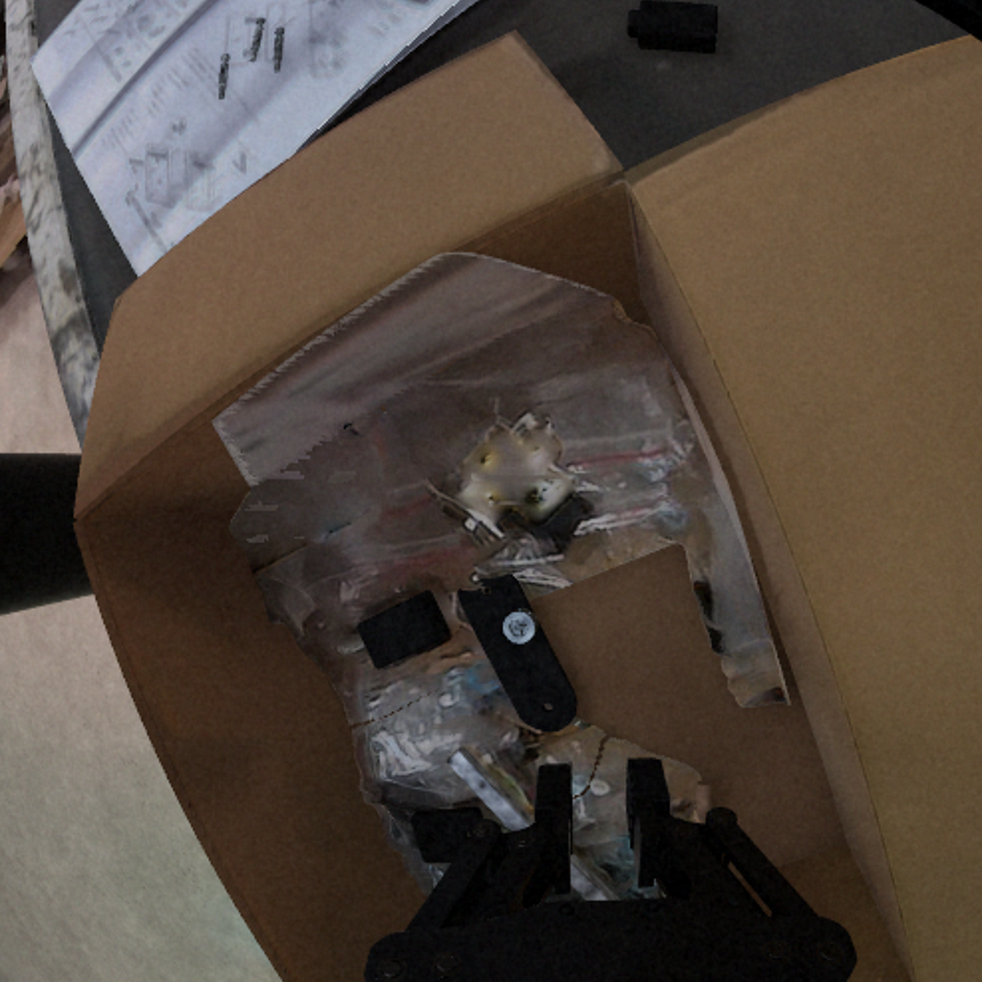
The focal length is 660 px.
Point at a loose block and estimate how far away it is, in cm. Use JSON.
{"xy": [390, 627], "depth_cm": 29.7}
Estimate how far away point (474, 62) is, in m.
0.206
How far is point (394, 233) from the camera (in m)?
0.190
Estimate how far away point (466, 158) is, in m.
0.191
